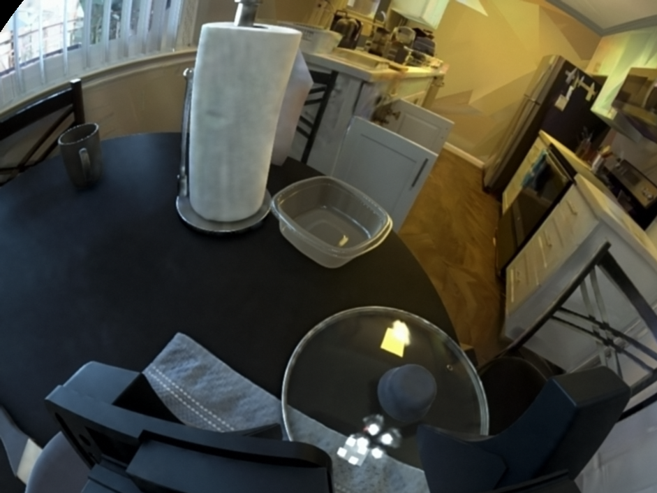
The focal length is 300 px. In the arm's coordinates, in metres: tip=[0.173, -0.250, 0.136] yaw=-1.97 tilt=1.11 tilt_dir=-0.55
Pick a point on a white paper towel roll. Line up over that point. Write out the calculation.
White paper towel roll: pixel (229, 109)
Where the gripper would land: (308, 458)
Gap right in the image ≈ -0.160 m
Gap up in the image ≈ 0.302 m
Image right, in the arm's axes = (cos(yaw), sin(yaw)) = (cos(-1.97), sin(-1.97)) = (-0.389, -0.921)
Image up, in the arm's axes = (-sin(yaw), cos(yaw)) = (0.921, -0.389)
Move = gap right × image right + gap up × image up = -0.160 × (-0.389, -0.921) + 0.302 × (0.921, -0.389) = (0.340, 0.030) m
Goal = tip + move = (0.173, -0.250) + (0.340, 0.030) = (0.513, -0.220) m
Length of the move = √(0.340² + 0.030²) = 0.341 m
Already lined up (within 0.02 m)? 0.341 ≥ 0.02, so no
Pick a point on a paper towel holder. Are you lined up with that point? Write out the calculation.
Paper towel holder: pixel (259, 217)
Where the gripper would land: (308, 458)
Gap right in the image ≈ -0.111 m
Gap up in the image ≈ 0.334 m
Image right, in the arm's axes = (cos(yaw), sin(yaw)) = (cos(-1.97), sin(-1.97)) = (-0.389, -0.921)
Image up, in the arm's axes = (-sin(yaw), cos(yaw)) = (0.921, -0.389)
Move = gap right × image right + gap up × image up = -0.111 × (-0.389, -0.921) + 0.334 × (0.921, -0.389) = (0.351, -0.028) m
Goal = tip + move = (0.173, -0.250) + (0.351, -0.028) = (0.524, -0.278) m
Length of the move = √(0.351² + (-0.028)²) = 0.352 m
Lined up (within 0.02 m)? 0.352 ≥ 0.02, so no
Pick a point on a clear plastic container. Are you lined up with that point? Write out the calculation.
Clear plastic container: pixel (308, 210)
Where the gripper would land: (308, 458)
Gap right in the image ≈ -0.033 m
Gap up in the image ≈ 0.400 m
Image right, in the arm's axes = (cos(yaw), sin(yaw)) = (cos(-1.97), sin(-1.97)) = (-0.389, -0.921)
Image up, in the arm's axes = (-sin(yaw), cos(yaw)) = (0.921, -0.389)
Move = gap right × image right + gap up × image up = -0.033 × (-0.389, -0.921) + 0.400 × (0.921, -0.389) = (0.381, -0.125) m
Goal = tip + move = (0.173, -0.250) + (0.381, -0.125) = (0.554, -0.375) m
Length of the move = √(0.381² + (-0.125)²) = 0.401 m
Lined up (within 0.02 m)? 0.401 ≥ 0.02, so no
